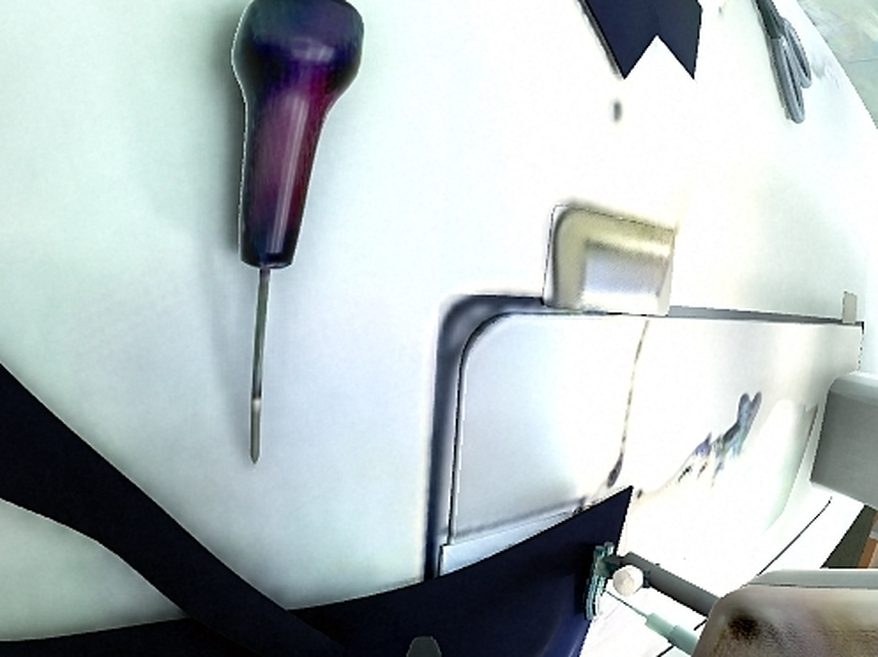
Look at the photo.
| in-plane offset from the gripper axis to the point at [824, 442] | 308 mm right / 60 mm down |
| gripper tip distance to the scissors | 324 mm |
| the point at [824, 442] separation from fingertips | 362 mm |
